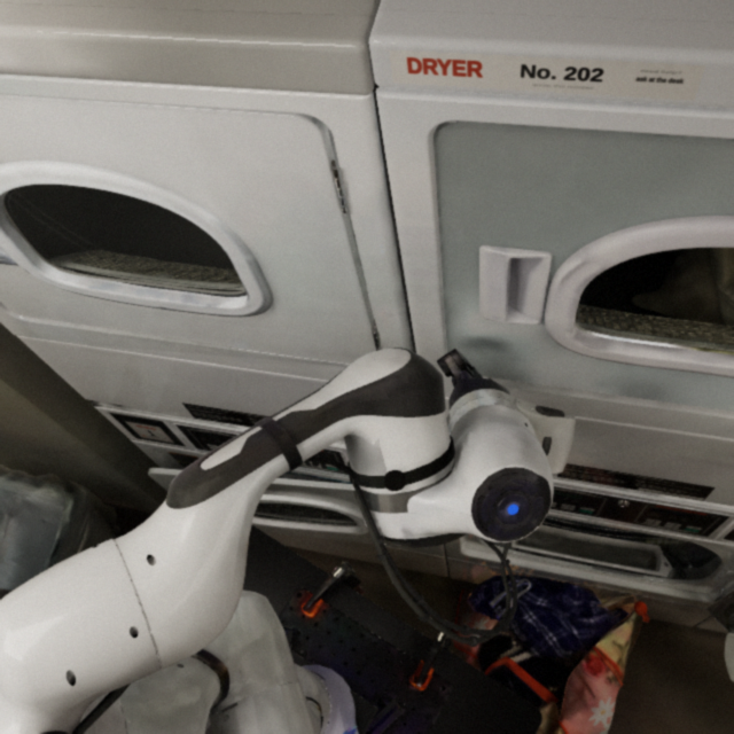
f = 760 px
the point at (x=655, y=217) → the point at (x=389, y=626) length (centimeters) ... 85.2
deeper of the point at (x=496, y=585) and the point at (x=664, y=155) ... point at (x=496, y=585)
distant one of the point at (x=655, y=217), the laundry bag located at (x=611, y=650) ... laundry bag located at (x=611, y=650)
